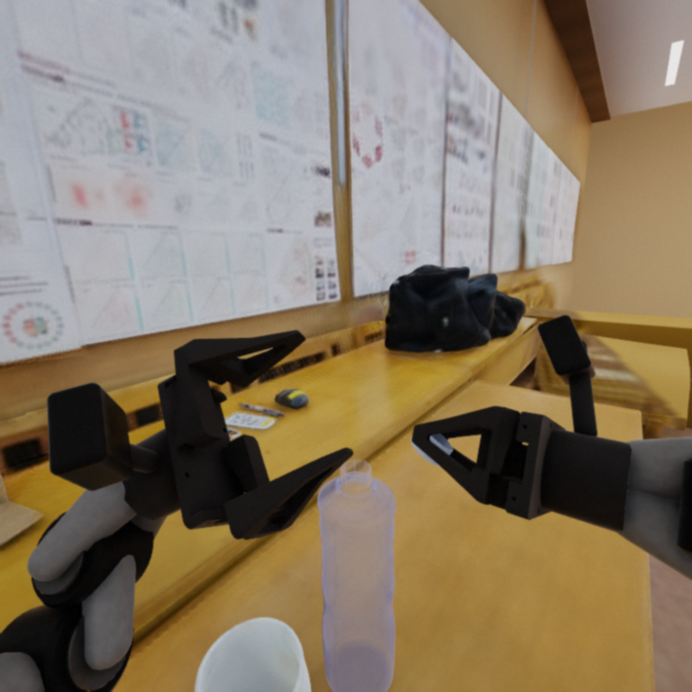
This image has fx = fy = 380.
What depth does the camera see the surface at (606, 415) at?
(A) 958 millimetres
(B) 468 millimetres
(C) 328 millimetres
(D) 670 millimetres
A
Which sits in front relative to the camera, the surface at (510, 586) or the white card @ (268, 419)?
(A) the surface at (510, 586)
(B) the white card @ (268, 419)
A
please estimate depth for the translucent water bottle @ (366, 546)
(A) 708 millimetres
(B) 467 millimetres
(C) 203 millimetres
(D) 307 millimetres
D
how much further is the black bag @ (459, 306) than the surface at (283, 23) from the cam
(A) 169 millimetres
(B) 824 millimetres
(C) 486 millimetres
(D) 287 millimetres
D
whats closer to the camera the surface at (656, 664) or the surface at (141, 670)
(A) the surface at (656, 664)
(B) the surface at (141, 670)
B
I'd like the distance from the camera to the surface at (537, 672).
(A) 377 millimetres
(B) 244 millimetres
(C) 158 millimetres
A
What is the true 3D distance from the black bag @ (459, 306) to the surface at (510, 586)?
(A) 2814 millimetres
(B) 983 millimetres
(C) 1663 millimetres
B
